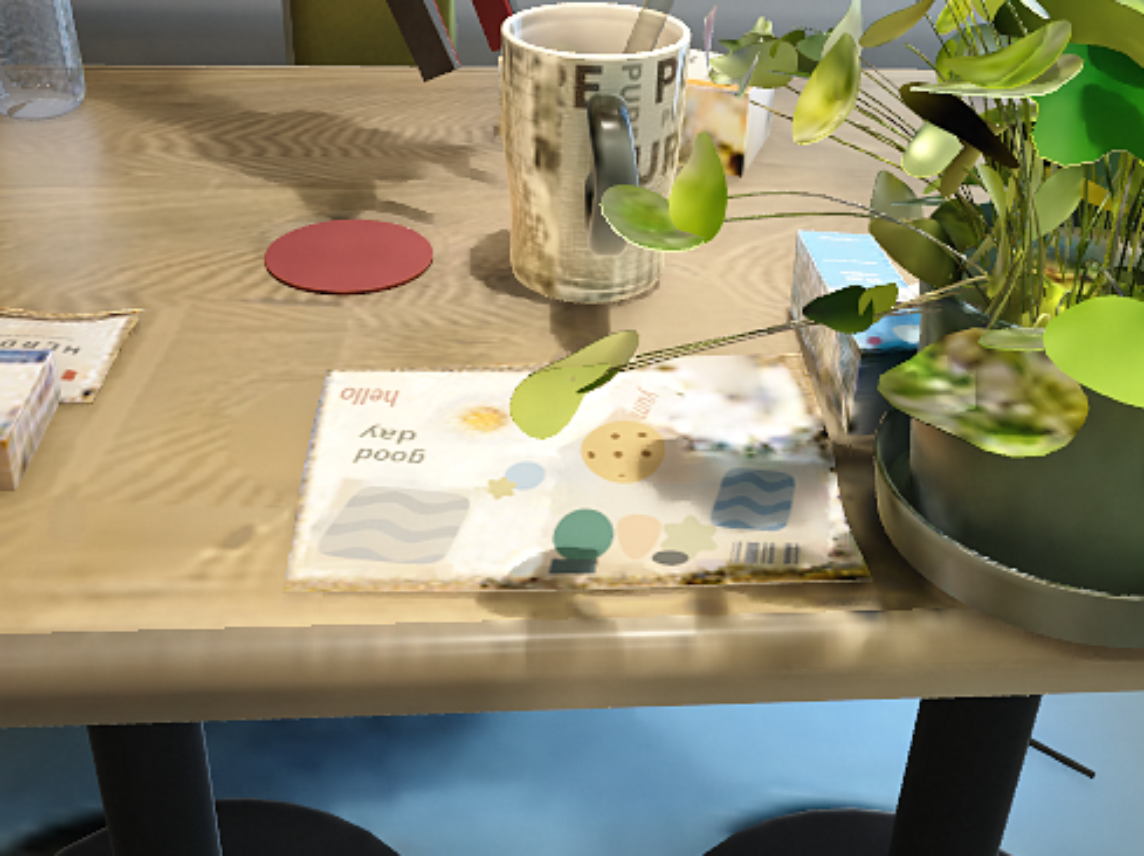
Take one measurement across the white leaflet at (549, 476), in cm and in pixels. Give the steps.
True span: about 21.7 cm
Edges: (302, 485), (834, 466)
Apparent span = sqrt((834 - 302)^2 + (485 - 466)^2) = 532 px
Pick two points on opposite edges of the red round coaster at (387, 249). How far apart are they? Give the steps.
True span: about 8.8 cm
Edges: (264, 257), (432, 257)
Apparent span = 432 - 264 = 168 px
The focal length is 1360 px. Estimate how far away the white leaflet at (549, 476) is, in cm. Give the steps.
Distance from the camera = focal length * true span / apparent span = 1360 * 21.7 / 532 = 55.5 cm
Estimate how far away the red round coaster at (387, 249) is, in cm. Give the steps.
Distance from the camera = focal length * true span / apparent span = 1360 * 8.8 / 168 = 71.2 cm
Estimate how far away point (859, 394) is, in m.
0.573
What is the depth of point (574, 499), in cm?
53.8
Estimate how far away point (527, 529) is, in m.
0.520
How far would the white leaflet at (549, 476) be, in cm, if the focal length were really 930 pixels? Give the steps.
Distance from the camera = focal length * true span / apparent span = 930 * 21.7 / 532 = 37.9 cm
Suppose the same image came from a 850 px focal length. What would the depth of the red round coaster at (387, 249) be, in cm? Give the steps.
Distance from the camera = focal length * true span / apparent span = 850 * 8.8 / 168 = 44.5 cm
